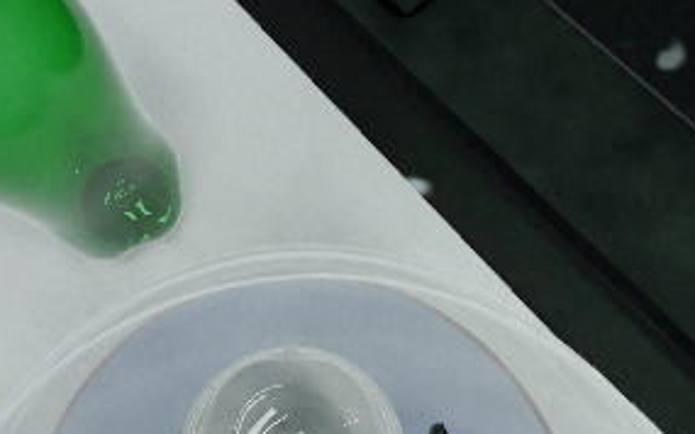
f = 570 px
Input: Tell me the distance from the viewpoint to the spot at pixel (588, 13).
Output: That's 25.1cm.
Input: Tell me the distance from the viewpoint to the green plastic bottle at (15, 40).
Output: That's 10.4cm.
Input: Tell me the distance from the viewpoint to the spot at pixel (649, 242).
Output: That's 22.9cm.
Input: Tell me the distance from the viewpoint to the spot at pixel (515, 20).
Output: That's 25.2cm.
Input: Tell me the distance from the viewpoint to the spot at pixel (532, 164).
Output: That's 23.5cm.
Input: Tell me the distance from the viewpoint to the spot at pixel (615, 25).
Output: That's 25.0cm.
